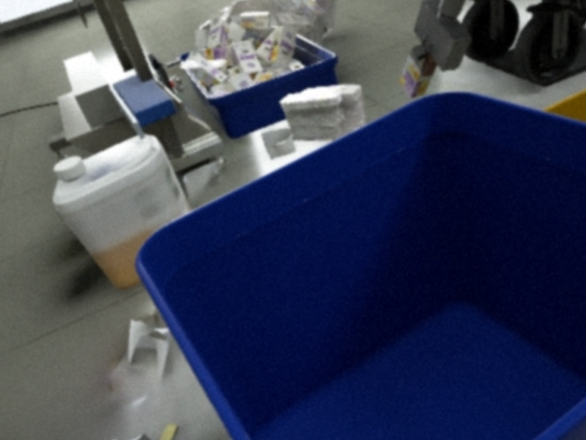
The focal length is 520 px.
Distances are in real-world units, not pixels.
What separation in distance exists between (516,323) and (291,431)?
1.208 ft

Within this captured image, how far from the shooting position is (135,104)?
1162 millimetres

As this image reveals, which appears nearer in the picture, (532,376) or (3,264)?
(532,376)

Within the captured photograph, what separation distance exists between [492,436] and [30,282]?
1078 millimetres

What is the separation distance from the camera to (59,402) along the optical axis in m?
0.910

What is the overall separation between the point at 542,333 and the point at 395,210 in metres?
0.274

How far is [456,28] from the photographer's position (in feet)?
3.663

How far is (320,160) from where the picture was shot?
2.007 feet

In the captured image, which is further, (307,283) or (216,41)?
(216,41)

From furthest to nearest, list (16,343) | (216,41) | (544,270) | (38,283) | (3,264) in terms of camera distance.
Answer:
(216,41)
(3,264)
(38,283)
(16,343)
(544,270)

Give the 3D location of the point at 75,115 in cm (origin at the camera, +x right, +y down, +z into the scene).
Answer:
(-62.3, -30.1, 151.8)

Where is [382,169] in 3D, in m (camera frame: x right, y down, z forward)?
(0.115, -0.065, 0.662)

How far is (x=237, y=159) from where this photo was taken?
1523mm

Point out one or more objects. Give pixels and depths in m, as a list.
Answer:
- juice carton (248, 62): 1.818 m
- blue plastic bin (250, 103): 1.588 m
- machine (102, 116): 1.371 m

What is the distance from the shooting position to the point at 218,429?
782 mm

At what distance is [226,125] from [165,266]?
43.37 inches

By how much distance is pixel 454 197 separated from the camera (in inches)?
28.81

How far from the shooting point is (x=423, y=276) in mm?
790
